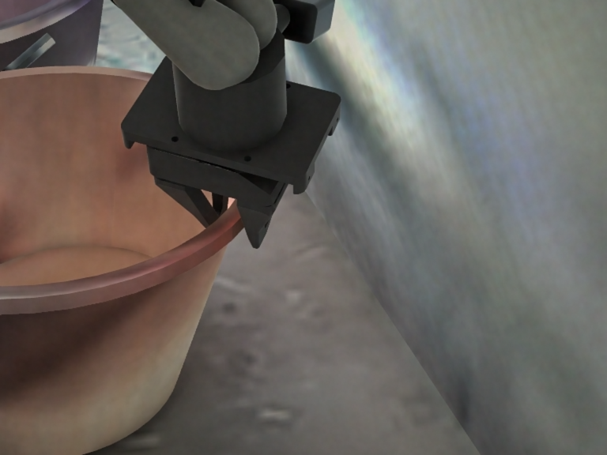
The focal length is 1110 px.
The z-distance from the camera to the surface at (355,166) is 788 mm.
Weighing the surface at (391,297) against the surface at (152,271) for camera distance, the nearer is the surface at (152,271).
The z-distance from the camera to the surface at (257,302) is 818 mm.
